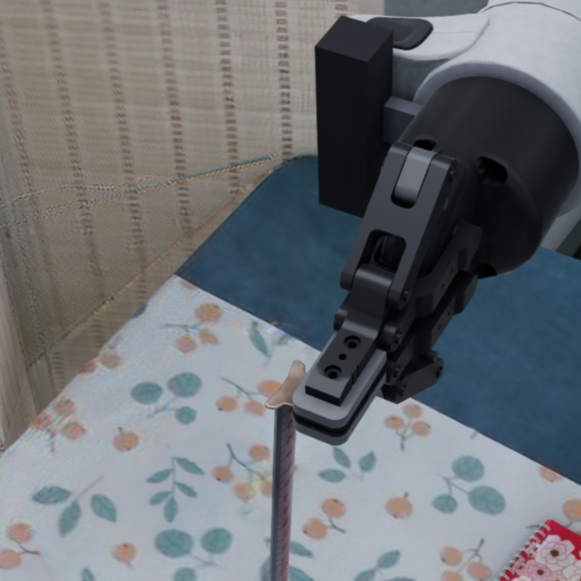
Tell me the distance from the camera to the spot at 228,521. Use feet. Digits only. 4.2
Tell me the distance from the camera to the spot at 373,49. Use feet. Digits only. 1.9
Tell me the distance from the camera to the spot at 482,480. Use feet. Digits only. 4.3
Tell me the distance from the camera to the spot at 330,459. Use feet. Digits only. 4.4
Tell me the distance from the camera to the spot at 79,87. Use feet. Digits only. 5.4
